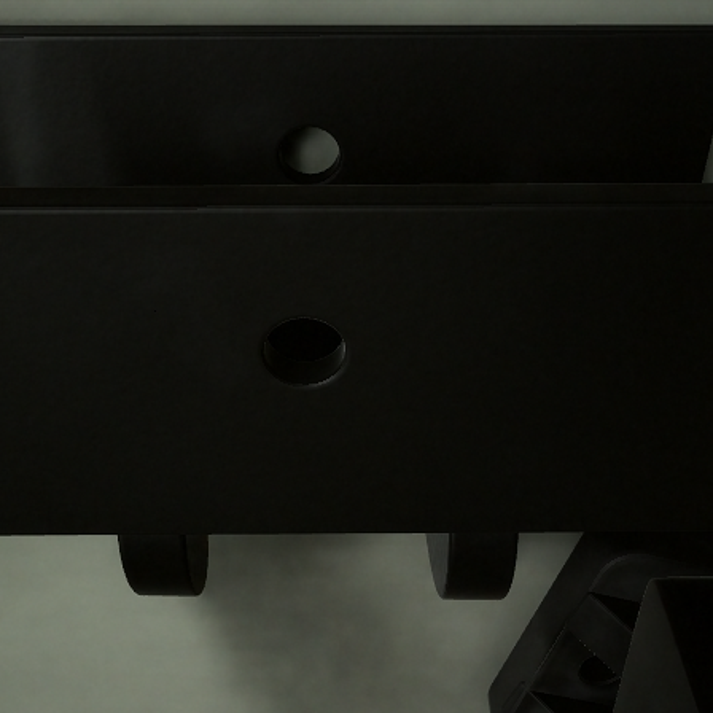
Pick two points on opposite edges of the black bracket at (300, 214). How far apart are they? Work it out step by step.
Actual size ≈ 4.4 cm
Edge pixels: (300, 25), (301, 534)
Size in pixels = √((301 - 300)² + (534 - 25)²) = 509 px
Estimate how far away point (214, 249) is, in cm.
7.2
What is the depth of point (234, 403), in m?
0.080
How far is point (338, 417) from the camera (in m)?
0.081
